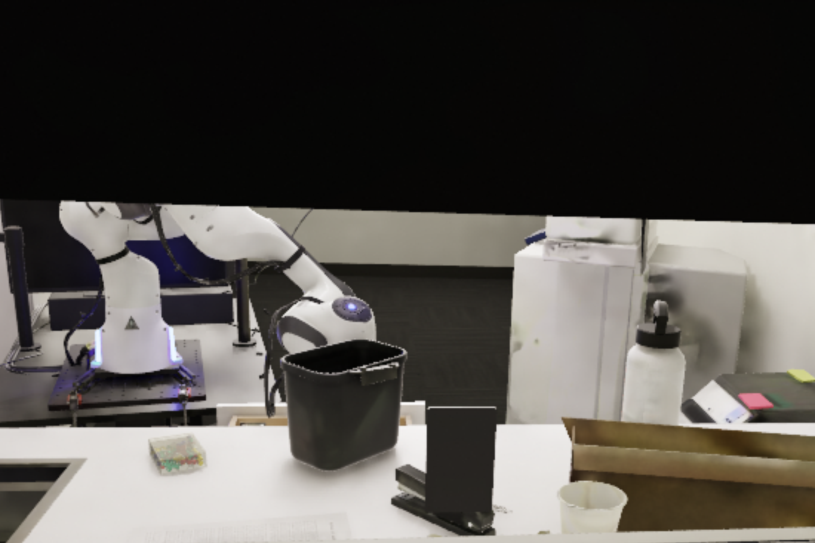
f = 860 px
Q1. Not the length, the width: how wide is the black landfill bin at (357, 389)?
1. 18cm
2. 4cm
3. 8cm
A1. 1

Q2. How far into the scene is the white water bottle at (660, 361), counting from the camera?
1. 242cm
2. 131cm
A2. 2

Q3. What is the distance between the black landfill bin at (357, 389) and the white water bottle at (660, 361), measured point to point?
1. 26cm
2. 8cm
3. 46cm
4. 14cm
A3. 3

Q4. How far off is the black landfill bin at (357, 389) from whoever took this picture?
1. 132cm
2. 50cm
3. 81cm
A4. 1

